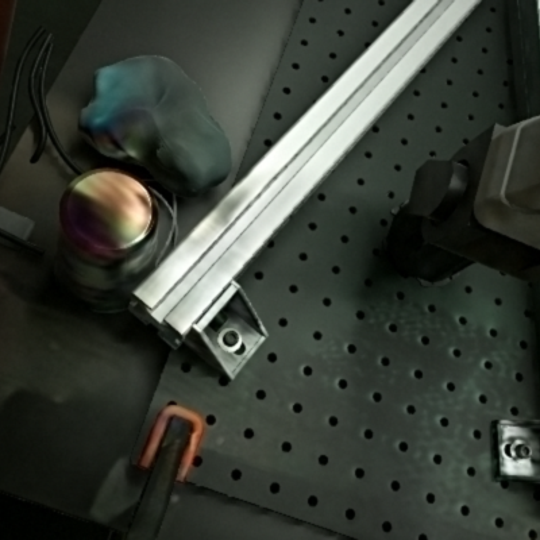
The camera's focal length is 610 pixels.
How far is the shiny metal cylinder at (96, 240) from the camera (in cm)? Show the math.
Physical size ≈ 5.3 cm
Endpoints: (56, 237), (156, 245)
Size in the image = sqrt((156 - 56)^2 + (245 - 237)^2) = 100 px
Depth = focal length * physical size / size in the image = 610 * 5.3 / 100 = 32.3 cm
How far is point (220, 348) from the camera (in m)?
0.388
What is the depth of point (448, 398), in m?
0.422
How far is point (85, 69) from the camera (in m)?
0.448
